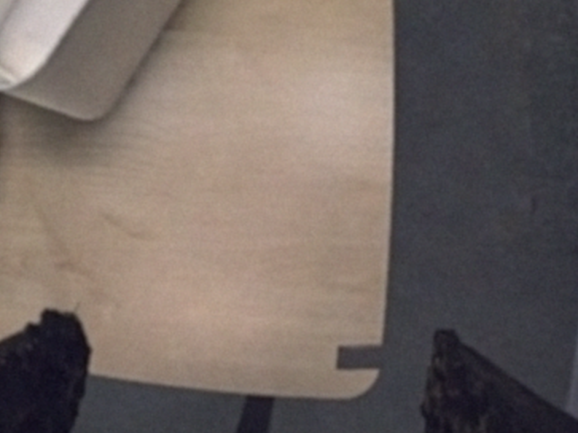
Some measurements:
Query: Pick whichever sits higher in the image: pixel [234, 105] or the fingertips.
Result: Pixel [234, 105] is higher in the image.
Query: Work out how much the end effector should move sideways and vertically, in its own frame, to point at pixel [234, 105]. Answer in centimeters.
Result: It's 4.4cm to the left and 3.7cm down.
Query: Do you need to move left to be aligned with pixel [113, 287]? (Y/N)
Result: Y
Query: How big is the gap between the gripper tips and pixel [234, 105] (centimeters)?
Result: It measures 33.2cm.
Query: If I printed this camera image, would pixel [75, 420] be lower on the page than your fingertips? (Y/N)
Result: Y.
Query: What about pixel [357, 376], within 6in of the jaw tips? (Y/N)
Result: N
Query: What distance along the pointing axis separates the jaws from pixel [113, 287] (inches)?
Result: Approx. 10.0in.
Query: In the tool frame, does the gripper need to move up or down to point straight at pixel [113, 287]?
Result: The gripper should go down.
